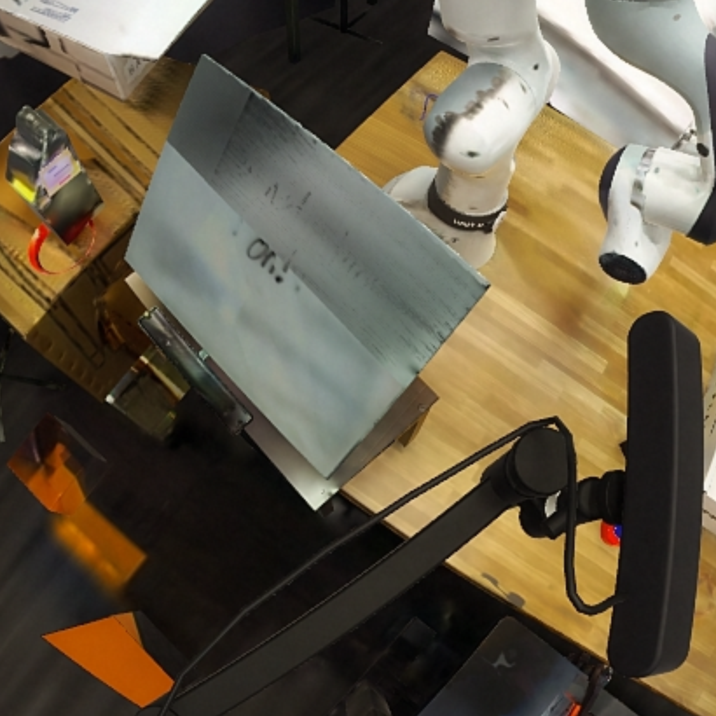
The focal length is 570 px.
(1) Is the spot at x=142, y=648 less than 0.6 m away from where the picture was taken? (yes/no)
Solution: No.
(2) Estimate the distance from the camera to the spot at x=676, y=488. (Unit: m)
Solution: ~0.219 m.
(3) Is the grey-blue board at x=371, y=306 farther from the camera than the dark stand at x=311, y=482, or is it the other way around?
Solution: The dark stand.
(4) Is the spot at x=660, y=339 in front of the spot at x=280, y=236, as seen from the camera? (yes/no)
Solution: Yes.
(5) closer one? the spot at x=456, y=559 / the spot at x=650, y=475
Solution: The spot at x=650, y=475.
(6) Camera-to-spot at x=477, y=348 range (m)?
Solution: ~0.913 m.
